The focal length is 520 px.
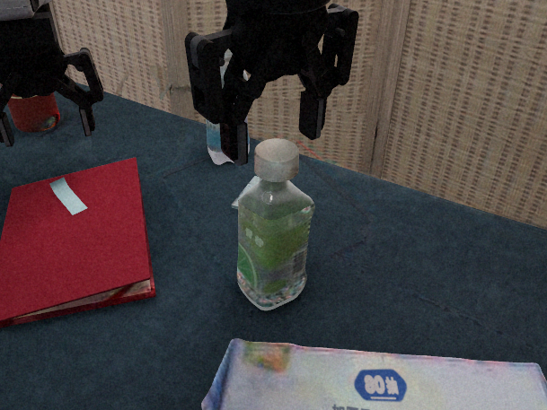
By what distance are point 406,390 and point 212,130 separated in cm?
44.9

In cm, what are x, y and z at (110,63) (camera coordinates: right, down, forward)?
(-42.2, -36.9, 133.7)

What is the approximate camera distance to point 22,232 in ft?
1.88

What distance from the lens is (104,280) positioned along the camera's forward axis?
1.642 ft

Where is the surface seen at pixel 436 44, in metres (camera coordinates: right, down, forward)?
(0.359, -0.354, 1.138)

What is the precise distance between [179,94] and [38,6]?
71.2 centimetres

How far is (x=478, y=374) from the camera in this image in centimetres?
33.3

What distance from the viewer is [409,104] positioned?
1.26 metres

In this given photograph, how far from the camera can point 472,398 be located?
0.32 m

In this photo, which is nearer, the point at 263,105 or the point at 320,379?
the point at 320,379

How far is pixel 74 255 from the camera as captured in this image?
533 mm

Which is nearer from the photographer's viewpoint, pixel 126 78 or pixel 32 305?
pixel 32 305

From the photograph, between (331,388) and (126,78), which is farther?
(126,78)

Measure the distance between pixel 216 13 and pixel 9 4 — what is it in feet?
2.27

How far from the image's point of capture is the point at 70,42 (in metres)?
1.41

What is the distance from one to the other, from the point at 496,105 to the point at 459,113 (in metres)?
0.09

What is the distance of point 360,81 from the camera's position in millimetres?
1268
